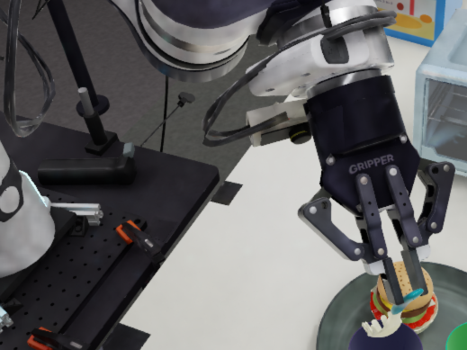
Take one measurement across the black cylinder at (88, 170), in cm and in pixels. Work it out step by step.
Actual size ≈ 16.8 cm
Opposite edges: (37, 179), (135, 162)
Size in the image = √((135 - 37)² + (179 - 162)²) = 99 px
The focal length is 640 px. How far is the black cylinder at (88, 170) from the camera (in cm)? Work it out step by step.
Depth = focal length × actual size / size in the image = 640 × 16.8 / 99 = 108.6 cm
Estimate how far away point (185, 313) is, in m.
0.852
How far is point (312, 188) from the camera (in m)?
1.013
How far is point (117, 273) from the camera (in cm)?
96.6
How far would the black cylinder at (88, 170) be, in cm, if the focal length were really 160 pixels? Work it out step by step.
Depth = focal length × actual size / size in the image = 160 × 16.8 / 99 = 27.2 cm
